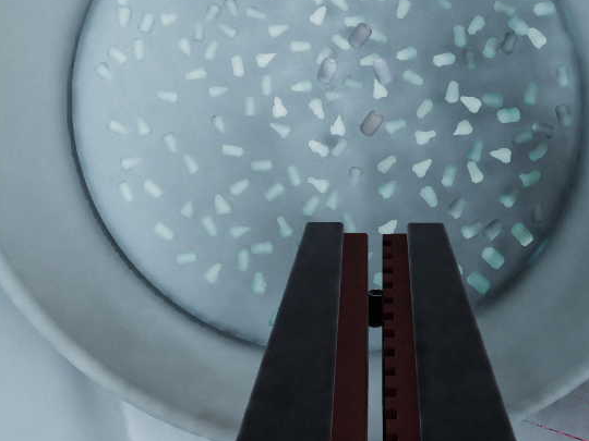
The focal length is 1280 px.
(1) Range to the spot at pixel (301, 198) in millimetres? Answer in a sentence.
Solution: The spot at pixel (301, 198) appears at a camera distance of 225 mm.
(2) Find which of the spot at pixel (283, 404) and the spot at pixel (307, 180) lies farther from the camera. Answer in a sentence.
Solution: Looking at the spot at pixel (283, 404) and the spot at pixel (307, 180), the one further back is the spot at pixel (307, 180).
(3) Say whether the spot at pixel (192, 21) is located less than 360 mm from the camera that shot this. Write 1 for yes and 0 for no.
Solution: 1
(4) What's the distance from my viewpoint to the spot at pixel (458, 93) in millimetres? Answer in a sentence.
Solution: The spot at pixel (458, 93) sits 229 mm from the camera.
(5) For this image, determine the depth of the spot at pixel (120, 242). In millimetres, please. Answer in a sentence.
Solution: The depth at the spot at pixel (120, 242) is 225 mm.
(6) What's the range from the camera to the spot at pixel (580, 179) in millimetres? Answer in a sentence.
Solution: The distance between the camera and the spot at pixel (580, 179) comes out to 229 mm.
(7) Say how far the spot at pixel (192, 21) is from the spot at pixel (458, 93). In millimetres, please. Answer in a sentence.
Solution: The distance separating the spot at pixel (192, 21) and the spot at pixel (458, 93) is roughly 49 mm.
